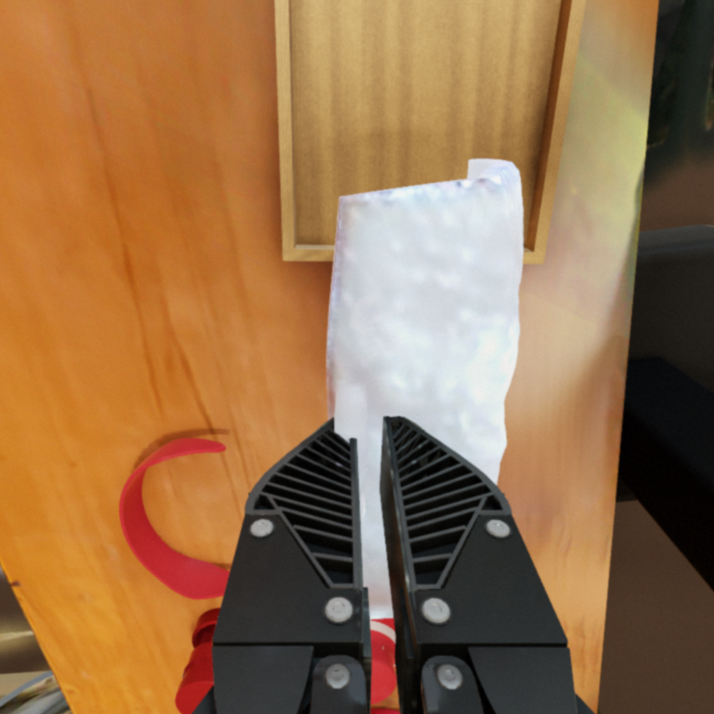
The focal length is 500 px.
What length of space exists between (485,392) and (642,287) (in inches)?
36.74

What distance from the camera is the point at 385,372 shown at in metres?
0.136

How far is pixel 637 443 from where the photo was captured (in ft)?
2.651

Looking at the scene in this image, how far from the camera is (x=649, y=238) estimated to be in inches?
38.16

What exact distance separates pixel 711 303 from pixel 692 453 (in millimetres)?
383

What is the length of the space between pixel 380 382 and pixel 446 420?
0.023m

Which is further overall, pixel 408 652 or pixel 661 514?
pixel 661 514

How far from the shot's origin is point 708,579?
0.675 meters

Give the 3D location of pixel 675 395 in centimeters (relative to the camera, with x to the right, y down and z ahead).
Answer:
(53.1, 6.4, 84.6)

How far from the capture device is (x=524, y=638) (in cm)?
8.0

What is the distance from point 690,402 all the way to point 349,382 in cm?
87.6

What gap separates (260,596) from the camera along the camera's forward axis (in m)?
0.086

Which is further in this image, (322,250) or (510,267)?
(322,250)

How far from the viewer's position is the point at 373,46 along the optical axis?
0.991 ft

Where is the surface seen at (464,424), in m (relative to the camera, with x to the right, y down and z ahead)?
(0.031, 0.019, 0.144)

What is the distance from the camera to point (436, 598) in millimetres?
86

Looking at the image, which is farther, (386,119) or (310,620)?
(386,119)
